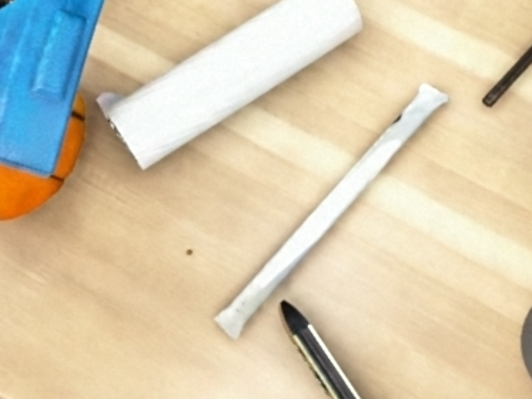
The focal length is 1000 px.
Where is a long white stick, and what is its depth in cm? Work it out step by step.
Location: (395, 136)
Opposite edges: (224, 329), (437, 90)
Apparent span = √((437 − 224)² + (329 − 90)²) = 320 px
Physical span ≈ 24.6 cm
Depth = focal length × physical span / apparent span = 1000 × 24.6 / 320 = 76.9 cm
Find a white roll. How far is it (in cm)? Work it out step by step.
Location: (170, 94)
Opposite edges: (217, 40), (255, 99)
Apparent span = √((255 − 217)² + (99 − 40)²) = 70 px
Physical span ≈ 5.3 cm
Depth = focal length × physical span / apparent span = 1000 × 5.3 / 70 = 75.7 cm
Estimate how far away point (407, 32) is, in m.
0.800
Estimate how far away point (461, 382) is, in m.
0.721
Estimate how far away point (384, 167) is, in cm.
77.0
